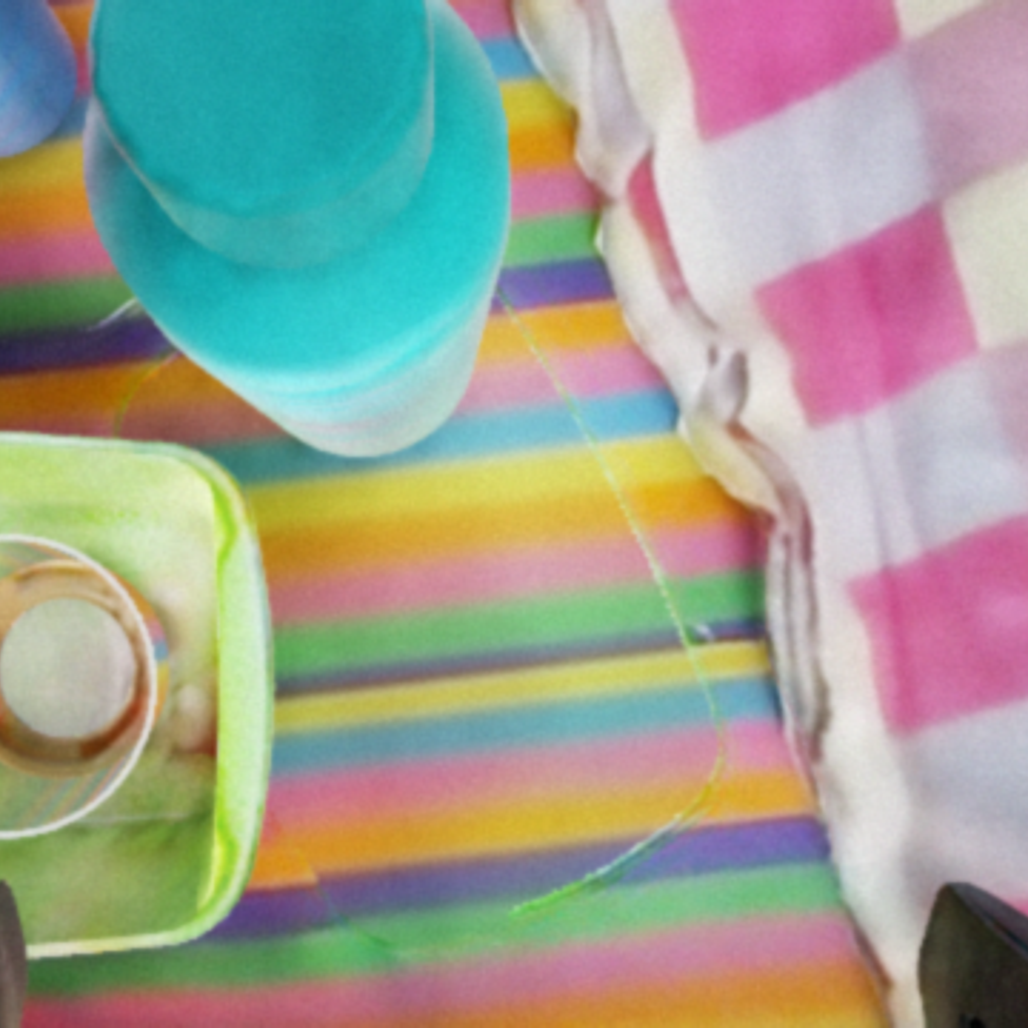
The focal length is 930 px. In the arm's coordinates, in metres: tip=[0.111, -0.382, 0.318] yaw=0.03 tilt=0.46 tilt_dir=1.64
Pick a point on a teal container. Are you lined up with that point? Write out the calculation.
Teal container: at (369, 329)
Spot straight below the gripper: (443, 650)
Offset right in the picture ≈ -0.017 m
Offset up in the picture ≈ 0.088 m
Picture right, in the arm's axes = (cos(yaw), sin(yaw)) = (cos(0.03), sin(0.03)) = (1.000, 0.030)
Picture up, in the arm's axes = (-sin(yaw), cos(yaw)) = (-0.030, 1.000)
Move = offset right × picture right + offset up × picture up = -0.017 × (1.000, 0.030) + 0.088 × (-0.030, 1.000) = (-0.020, 0.087) m
New position = tip + move = (0.111, -0.382) + (-0.020, 0.087) = (0.091, -0.295) m
Length of the move = √((-0.020)² + 0.087²) = 0.089 m
Lined up (within 0.02 m)? 0.089 ≥ 0.02, so no
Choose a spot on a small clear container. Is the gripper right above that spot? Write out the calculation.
Small clear container: at (21, 638)
Spot straight below the gripper: (443, 650)
Offset right in the picture ≈ -0.178 m
Offset up in the picture ≈ 0.006 m
Picture right, in the arm's axes = (cos(yaw), sin(yaw)) = (cos(0.03), sin(0.03)) = (1.000, 0.030)
Picture up, in the arm's axes = (-sin(yaw), cos(yaw)) = (-0.030, 1.000)
Move = offset right × picture right + offset up × picture up = -0.178 × (1.000, 0.030) + 0.006 × (-0.030, 1.000) = (-0.178, 0.001) m
New position = tip + move = (0.111, -0.382) + (-0.178, 0.001) = (-0.067, -0.381) m
Length of the move = √((-0.178)² + 0.001²) = 0.178 m
Lined up (within 0.02 m)? 0.178 ≥ 0.02, so no
